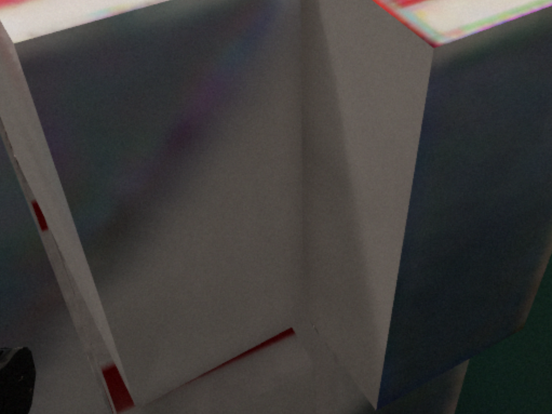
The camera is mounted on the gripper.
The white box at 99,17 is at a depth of 145 mm.
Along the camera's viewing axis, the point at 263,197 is 203 mm out.
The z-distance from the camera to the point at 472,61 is 140 mm.
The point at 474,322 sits 226 mm from the camera.
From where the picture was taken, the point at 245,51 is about 167 mm away.
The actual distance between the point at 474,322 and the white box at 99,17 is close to 143 mm.
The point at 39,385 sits 212 mm from the camera.
